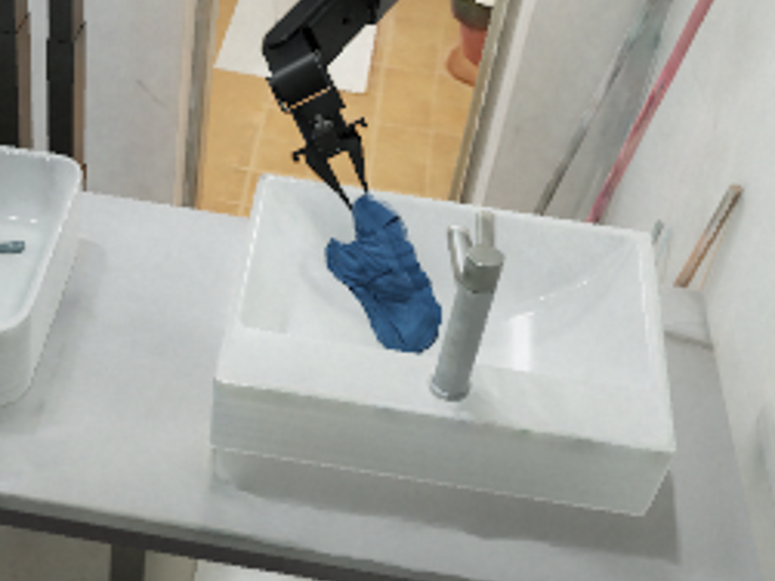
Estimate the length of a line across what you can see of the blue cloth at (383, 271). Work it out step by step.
True span ~ 17.1 cm
Endpoints: (355, 230), (433, 342)
Span in pixels = sqrt((433 - 355)**2 + (342 - 230)**2) = 136 px
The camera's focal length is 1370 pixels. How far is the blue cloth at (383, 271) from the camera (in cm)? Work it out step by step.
Distance from the camera = focal length * true span / span in pixels = 1370 * 17.1 / 136 = 172.3 cm
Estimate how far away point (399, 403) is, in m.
1.58
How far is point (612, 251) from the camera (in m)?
1.86
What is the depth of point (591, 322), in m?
1.81
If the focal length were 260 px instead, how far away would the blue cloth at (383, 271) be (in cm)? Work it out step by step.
Distance from the camera = focal length * true span / span in pixels = 260 * 17.1 / 136 = 32.7 cm
